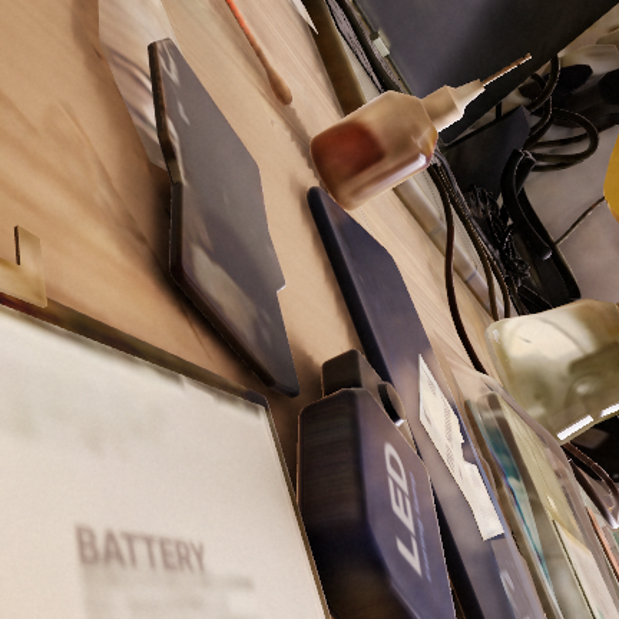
The span of the small dropper bottle @ (364, 138) from edge to edge is 25 mm.
End to end, the small dropper bottle @ (364, 138) spans about 36 mm.
Along the camera's viewing axis, the black cable @ (454, 204) is 455 mm out.
